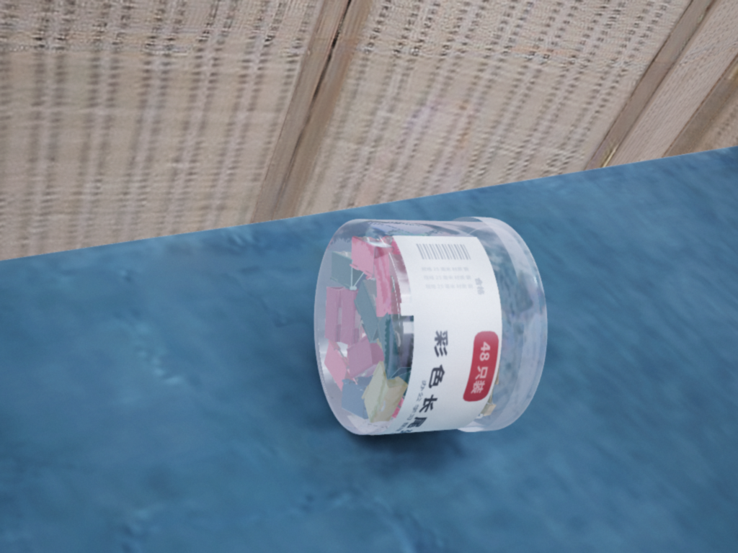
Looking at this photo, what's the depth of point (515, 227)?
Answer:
57.8 cm
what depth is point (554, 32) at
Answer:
119.7 cm
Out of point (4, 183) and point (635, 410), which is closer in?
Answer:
Point (635, 410)
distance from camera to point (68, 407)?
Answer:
36.4 cm
